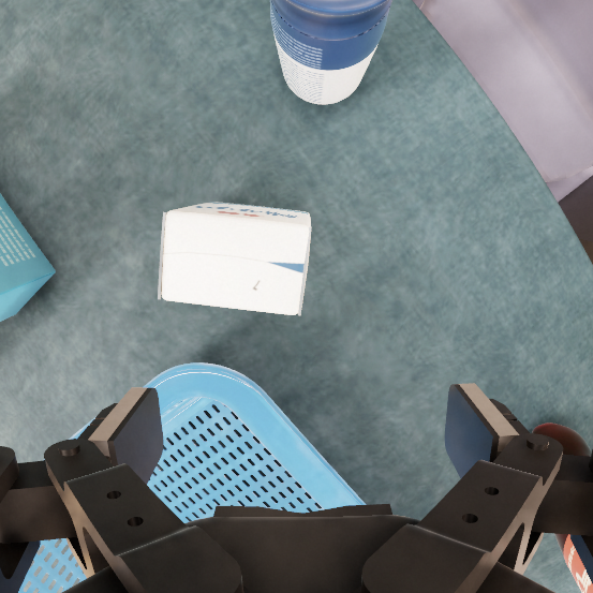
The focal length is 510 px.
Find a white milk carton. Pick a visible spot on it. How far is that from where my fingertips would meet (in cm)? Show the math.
Where the fingertips would meet: pixel (303, 409), depth ≈ 15.1 cm
White milk carton: pixel (240, 271), depth ≈ 21.8 cm
Forward = object depth − fingertip depth = 21.8 − 15.1 = 6.7 cm
Right of the fingertips ≈ -2.8 cm
Down from the fingertips ≈ -4.9 cm
Distance = √(forward² + right² + down²) = √(6.7² + (-2.8)² + (-4.9)²) = 8.8 cm
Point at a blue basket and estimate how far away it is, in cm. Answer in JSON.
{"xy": [181, 393], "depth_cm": 23.2}
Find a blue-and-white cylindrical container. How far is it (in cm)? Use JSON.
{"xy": [335, 79], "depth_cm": 22.0}
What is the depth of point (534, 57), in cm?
42.5
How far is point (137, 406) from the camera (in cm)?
12.5
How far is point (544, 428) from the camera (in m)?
0.339
